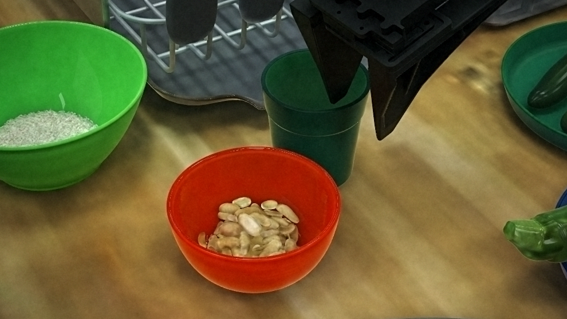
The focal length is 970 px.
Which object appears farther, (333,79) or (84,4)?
(84,4)

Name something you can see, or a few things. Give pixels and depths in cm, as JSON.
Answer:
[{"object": "large green zucchini", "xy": [527, 236], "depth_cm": 59.6}, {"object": "bright green bowl", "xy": [86, 60], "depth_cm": 76.1}, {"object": "dark green vegetable", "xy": [553, 86], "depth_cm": 76.8}]

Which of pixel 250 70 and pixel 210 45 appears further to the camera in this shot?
pixel 250 70

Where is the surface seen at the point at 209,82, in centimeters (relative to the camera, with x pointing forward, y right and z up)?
(77.1, -5.8, 6.1)

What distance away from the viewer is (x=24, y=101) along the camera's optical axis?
30.06 inches

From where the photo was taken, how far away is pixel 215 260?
584 millimetres

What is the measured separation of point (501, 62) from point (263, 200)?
25.2 cm

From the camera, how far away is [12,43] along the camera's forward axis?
0.753 m

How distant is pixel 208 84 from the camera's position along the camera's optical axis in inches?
30.28

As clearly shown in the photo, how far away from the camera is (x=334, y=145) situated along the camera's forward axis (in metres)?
0.669

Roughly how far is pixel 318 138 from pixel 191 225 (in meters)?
0.104

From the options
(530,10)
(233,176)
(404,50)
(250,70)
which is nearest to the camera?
(404,50)

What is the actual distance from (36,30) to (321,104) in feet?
0.753

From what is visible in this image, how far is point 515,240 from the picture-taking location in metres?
0.595

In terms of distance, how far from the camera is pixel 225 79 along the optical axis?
0.775 metres

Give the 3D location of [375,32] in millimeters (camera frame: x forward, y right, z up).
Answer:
(553, 53, 72)

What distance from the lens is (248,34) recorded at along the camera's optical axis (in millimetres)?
824

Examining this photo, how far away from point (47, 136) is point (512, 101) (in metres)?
0.360
